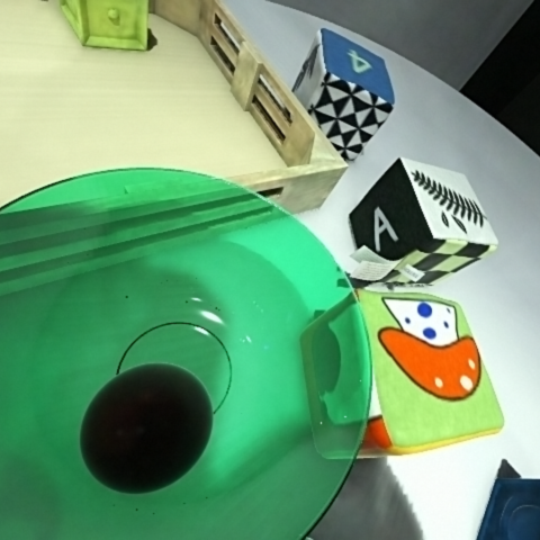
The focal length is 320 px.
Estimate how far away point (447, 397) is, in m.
0.152
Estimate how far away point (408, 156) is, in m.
0.425
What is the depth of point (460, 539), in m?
0.204
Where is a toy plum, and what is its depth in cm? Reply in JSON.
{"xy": [135, 442], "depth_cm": 11.9}
